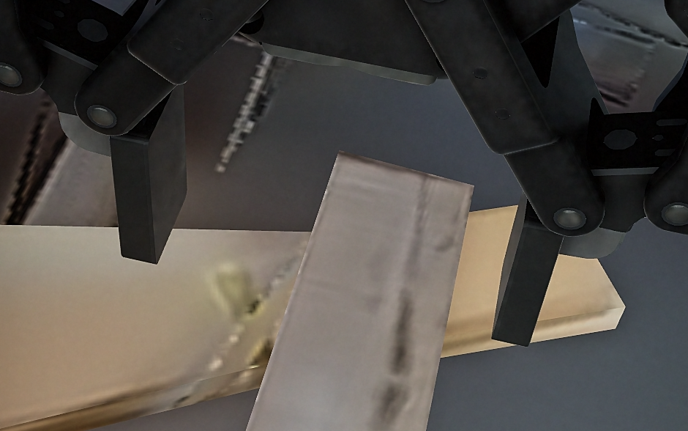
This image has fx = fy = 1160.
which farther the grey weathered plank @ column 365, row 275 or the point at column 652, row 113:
grey weathered plank @ column 365, row 275
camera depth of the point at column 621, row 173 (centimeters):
20.7
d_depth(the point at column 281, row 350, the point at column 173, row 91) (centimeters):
9.9
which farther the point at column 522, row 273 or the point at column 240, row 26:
point at column 522, row 273
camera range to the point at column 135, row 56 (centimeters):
20.0
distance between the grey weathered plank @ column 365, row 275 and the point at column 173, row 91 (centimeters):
13.3
